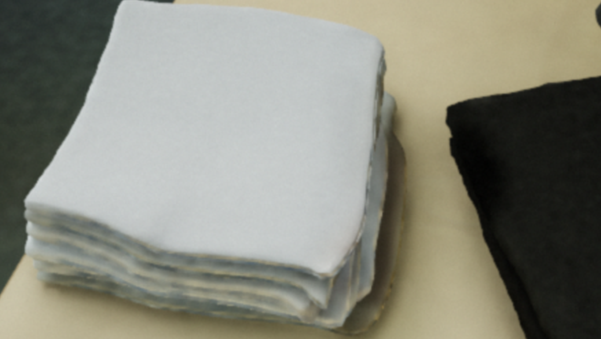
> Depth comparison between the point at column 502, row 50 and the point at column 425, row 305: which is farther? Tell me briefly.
My answer is the point at column 502, row 50.
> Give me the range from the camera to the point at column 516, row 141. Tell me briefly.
Estimated at 55.7 cm.
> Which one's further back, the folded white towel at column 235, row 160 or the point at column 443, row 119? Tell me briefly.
That would be the point at column 443, row 119.
